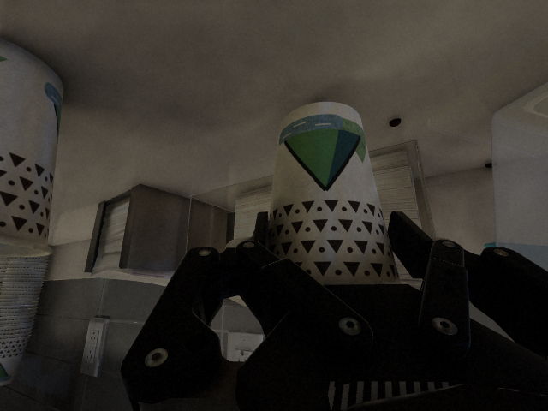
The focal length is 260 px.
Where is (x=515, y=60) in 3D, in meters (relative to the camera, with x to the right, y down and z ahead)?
(0.151, -0.091, 0.165)

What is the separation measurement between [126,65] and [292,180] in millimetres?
129

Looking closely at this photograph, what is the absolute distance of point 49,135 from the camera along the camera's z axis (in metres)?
0.160

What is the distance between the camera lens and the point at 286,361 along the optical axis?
6.8cm

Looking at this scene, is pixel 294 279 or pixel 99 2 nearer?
pixel 294 279

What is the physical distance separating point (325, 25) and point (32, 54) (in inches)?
6.84

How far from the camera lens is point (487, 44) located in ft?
0.506

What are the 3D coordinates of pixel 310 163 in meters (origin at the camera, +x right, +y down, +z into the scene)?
(0.021, -0.024, 0.149)

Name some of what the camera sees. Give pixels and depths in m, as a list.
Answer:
- metal napkin holder [155, 241]: 0.354 m

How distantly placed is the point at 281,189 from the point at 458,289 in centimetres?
9.8

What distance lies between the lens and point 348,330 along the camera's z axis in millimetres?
68

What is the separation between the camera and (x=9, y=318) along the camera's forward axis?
712mm

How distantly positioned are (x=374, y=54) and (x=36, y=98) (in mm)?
203

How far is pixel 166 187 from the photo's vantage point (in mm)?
366

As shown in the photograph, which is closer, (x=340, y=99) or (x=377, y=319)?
(x=377, y=319)

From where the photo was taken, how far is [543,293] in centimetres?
8.9

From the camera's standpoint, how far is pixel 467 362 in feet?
0.219

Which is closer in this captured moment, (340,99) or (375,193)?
(375,193)
